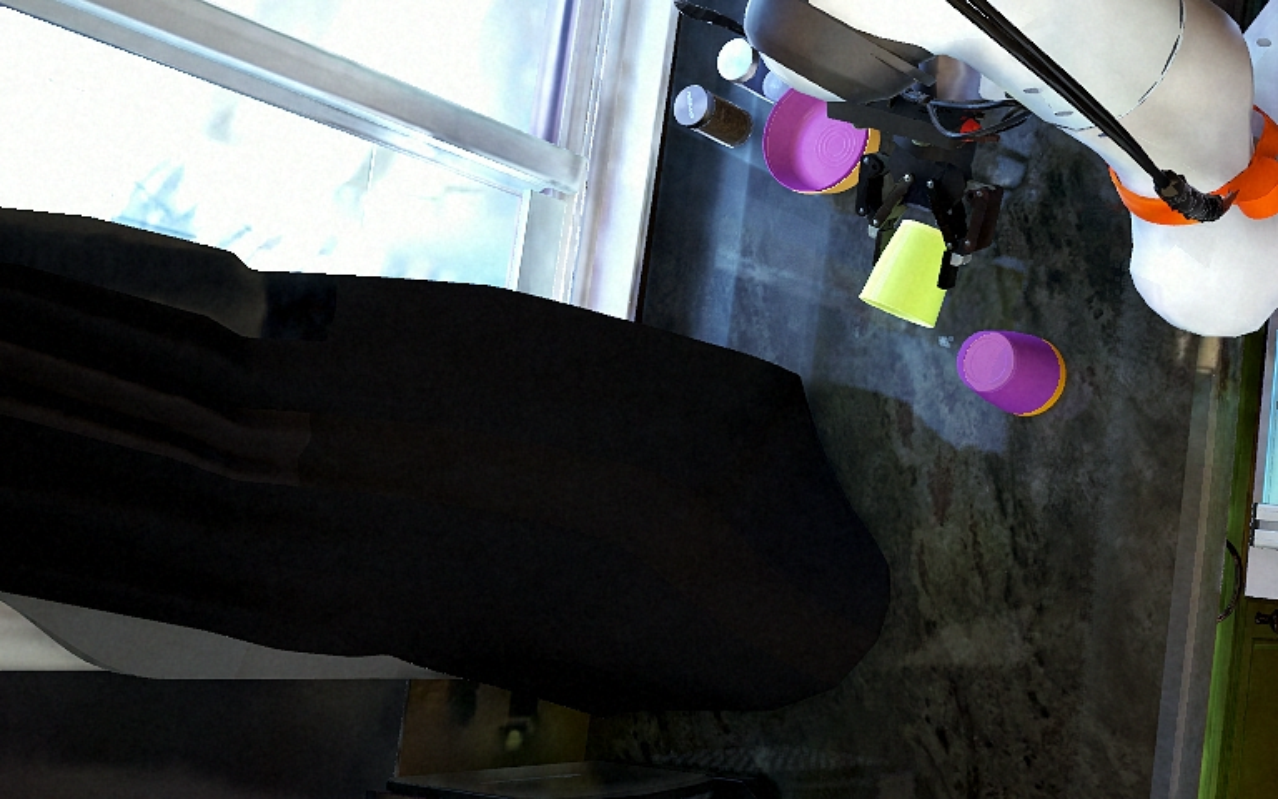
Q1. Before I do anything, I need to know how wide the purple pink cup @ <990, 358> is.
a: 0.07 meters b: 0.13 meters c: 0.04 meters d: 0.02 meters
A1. a

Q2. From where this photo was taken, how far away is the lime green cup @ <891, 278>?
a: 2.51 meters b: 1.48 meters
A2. b

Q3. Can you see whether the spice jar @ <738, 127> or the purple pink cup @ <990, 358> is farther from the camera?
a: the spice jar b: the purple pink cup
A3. a

